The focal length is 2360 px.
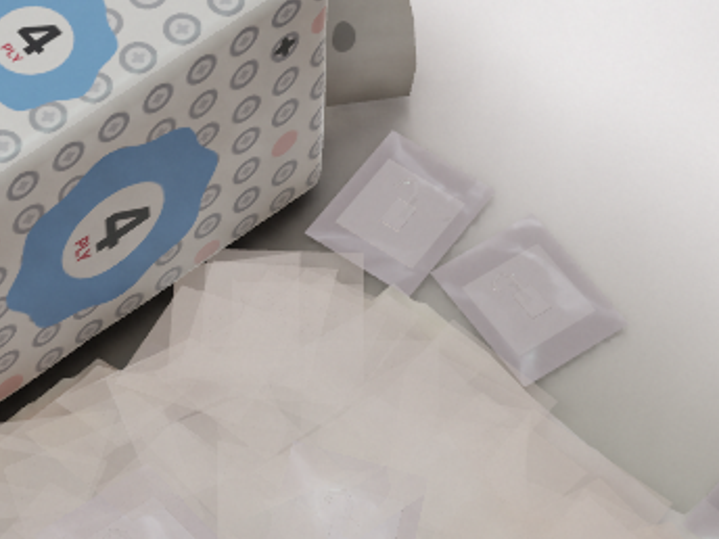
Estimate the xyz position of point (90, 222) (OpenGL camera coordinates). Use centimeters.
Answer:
(-10.2, 1.8, -89.3)

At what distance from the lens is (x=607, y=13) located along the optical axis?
3.529ft

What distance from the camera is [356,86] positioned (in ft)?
3.367

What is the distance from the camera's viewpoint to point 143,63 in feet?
2.805

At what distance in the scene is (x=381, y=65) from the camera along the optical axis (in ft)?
3.333

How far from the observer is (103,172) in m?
0.873

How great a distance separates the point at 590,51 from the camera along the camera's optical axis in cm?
106.4

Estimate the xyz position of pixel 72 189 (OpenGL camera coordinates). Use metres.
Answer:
(-0.106, 0.030, -0.866)

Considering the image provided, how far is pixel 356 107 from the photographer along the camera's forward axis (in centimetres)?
104.4

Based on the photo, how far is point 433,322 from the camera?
98.6cm

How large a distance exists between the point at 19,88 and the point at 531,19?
0.305 meters

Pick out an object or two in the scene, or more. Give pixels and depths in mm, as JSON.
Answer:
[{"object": "small translucent packet", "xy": [393, 230], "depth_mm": 1004}]
